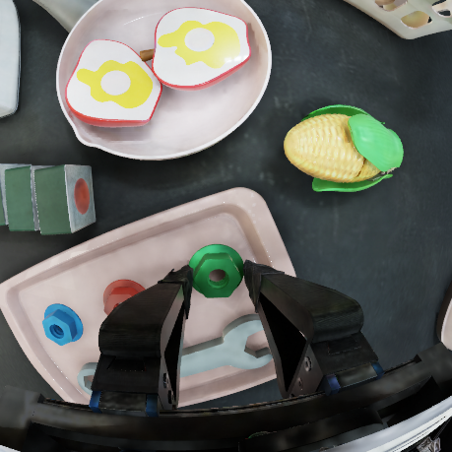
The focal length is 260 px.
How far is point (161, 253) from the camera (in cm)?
15.8
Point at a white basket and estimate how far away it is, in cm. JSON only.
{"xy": [365, 6], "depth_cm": 11.1}
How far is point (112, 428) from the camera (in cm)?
4.9
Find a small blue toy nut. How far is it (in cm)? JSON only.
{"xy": [73, 331], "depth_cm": 16.0}
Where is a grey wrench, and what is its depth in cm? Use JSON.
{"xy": [228, 348], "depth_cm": 16.6}
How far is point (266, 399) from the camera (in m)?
0.20
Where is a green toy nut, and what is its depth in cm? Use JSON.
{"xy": [206, 264], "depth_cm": 13.9}
